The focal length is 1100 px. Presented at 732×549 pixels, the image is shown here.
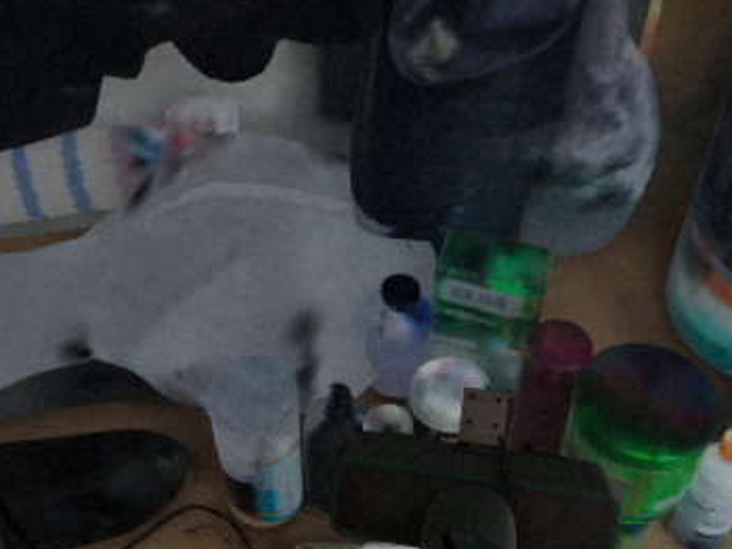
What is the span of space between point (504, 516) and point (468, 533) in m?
0.06

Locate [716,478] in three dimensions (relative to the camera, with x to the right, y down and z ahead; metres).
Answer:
(0.246, 0.144, 0.788)

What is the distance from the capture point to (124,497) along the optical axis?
0.84 metres

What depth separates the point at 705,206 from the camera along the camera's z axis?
2.948ft

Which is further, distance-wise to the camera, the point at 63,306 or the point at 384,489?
the point at 63,306

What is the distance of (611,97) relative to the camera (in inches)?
34.17

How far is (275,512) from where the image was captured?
33.55 inches

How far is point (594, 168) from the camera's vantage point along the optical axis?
92.3 centimetres

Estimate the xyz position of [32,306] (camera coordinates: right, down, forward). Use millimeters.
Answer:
(-270, 26, 878)

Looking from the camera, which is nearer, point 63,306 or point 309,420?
point 309,420

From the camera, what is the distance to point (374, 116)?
2.861ft

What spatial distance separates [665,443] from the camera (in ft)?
2.36

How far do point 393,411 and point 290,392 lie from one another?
0.252ft

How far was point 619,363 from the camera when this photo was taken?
0.76 metres

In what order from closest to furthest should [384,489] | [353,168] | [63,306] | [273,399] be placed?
[384,489] → [273,399] → [63,306] → [353,168]

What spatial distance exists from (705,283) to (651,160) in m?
0.11

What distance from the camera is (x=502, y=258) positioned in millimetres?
859

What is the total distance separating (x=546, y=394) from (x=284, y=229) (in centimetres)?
27.0

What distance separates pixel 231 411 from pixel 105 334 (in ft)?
0.51

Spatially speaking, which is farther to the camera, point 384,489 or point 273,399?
point 273,399

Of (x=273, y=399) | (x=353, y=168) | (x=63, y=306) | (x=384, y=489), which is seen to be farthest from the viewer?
(x=353, y=168)

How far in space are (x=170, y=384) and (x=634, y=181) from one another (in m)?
0.43

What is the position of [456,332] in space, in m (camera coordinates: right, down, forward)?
(0.073, 0.047, 0.903)
